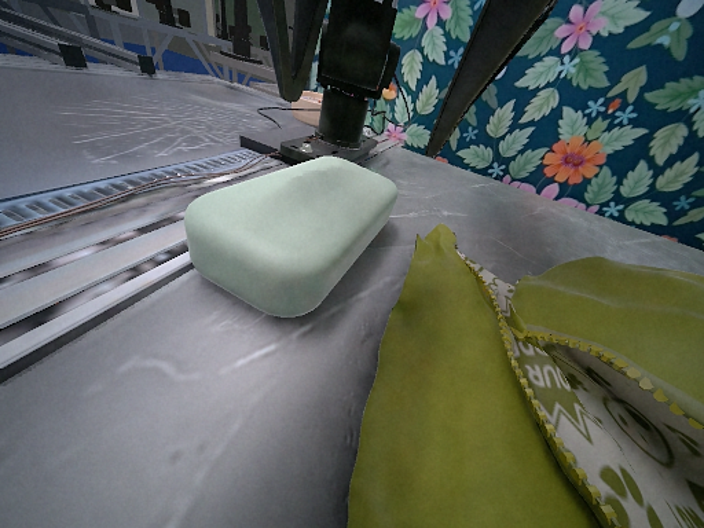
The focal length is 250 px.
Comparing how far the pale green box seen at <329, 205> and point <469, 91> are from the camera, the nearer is point <469, 91>.
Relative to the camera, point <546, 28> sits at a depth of 45.2 centimeters.
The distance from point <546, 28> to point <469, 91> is 57.7 centimeters.
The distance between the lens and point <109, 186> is 19.2 centimeters.
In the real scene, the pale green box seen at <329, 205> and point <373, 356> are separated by 9.4 centimeters, point to point.
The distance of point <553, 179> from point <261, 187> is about 65.7 centimeters.
